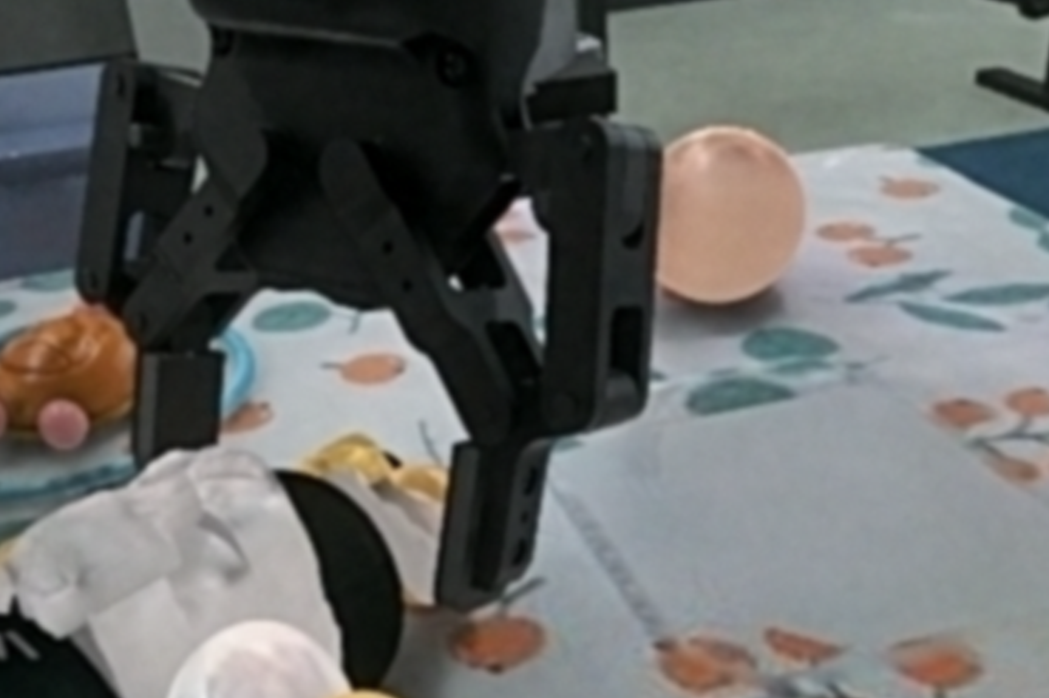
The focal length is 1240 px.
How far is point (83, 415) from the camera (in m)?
0.409
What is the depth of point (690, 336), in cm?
44.8
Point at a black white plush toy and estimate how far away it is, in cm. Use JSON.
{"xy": [282, 585], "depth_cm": 24.3}
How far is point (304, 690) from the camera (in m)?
0.204
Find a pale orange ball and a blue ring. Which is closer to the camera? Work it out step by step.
Pale orange ball: pixel (738, 225), depth: about 43.4 cm
Blue ring: pixel (41, 489), depth: about 38.4 cm
Compare the depths: 38.4 < 43.4
Closer to the camera: blue ring
